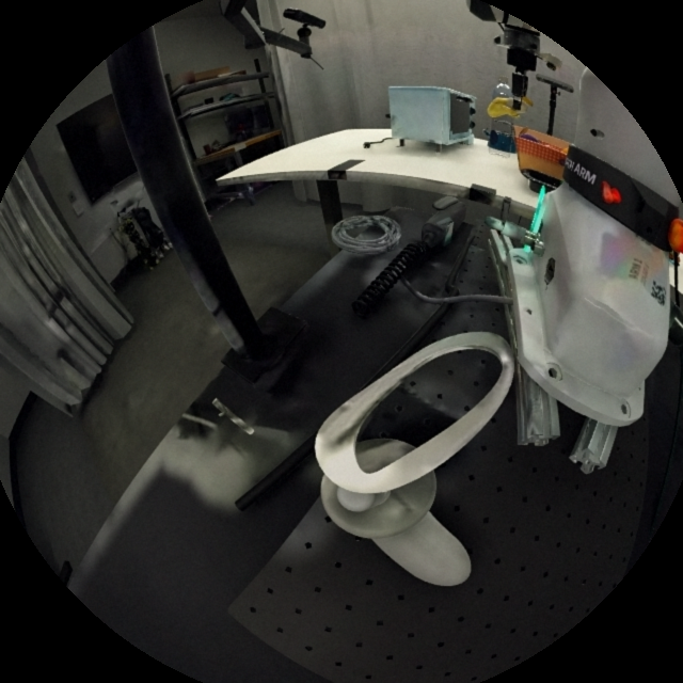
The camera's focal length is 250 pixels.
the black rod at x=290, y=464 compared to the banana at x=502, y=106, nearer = the black rod
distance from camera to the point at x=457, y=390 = 19.6 centimeters
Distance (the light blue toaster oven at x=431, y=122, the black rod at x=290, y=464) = 81.1 centimeters
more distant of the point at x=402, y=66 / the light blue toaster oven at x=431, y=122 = the point at x=402, y=66
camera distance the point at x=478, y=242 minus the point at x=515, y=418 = 15.5 centimeters
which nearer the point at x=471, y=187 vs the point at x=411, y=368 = the point at x=411, y=368
